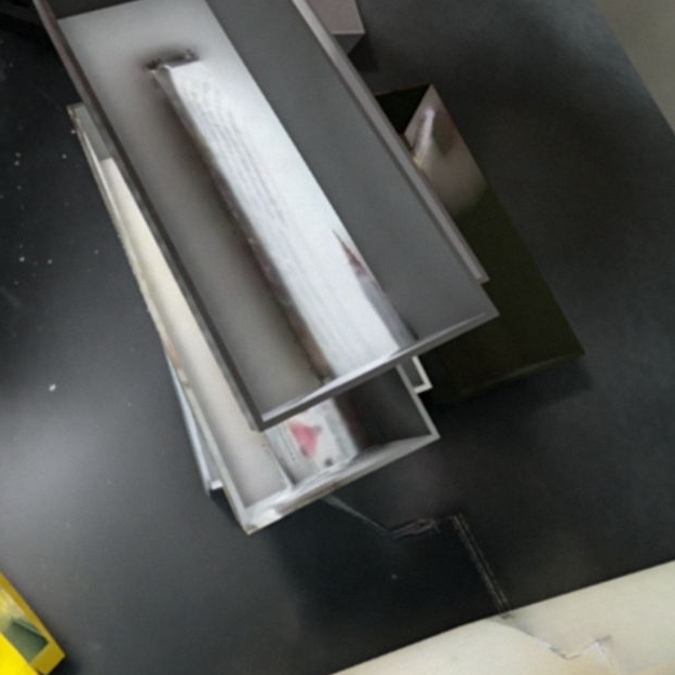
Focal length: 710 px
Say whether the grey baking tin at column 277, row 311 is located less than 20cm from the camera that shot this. No.
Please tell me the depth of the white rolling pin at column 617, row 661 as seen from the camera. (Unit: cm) Relative to the camera, the white rolling pin at column 617, row 661 sits at a depth of 46.2cm.
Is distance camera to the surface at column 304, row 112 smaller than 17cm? No.
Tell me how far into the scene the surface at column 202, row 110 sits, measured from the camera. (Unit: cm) From the look of it, the surface at column 202, row 110 is 35.3cm from the camera.
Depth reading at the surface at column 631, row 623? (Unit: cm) The camera depth at the surface at column 631, row 623 is 47.5cm.
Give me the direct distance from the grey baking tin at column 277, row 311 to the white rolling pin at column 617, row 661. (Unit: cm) The Euclidean distance from the grey baking tin at column 277, row 311 to the white rolling pin at column 617, row 661 measures 31.3cm.
